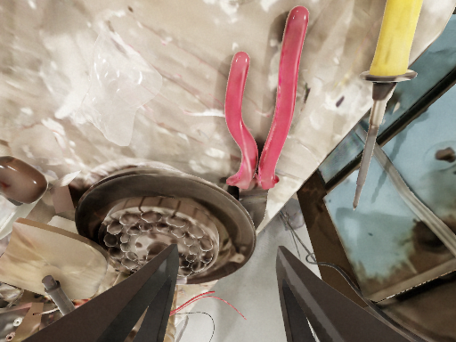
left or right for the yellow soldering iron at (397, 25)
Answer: right
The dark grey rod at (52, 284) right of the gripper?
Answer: no
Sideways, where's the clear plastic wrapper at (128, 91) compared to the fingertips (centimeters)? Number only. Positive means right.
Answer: -7.4
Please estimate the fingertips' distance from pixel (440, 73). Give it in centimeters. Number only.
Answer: 37.3
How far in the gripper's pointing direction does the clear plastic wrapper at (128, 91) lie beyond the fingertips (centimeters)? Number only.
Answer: 8.3
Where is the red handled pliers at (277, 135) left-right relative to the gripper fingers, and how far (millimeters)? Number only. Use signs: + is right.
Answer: +40
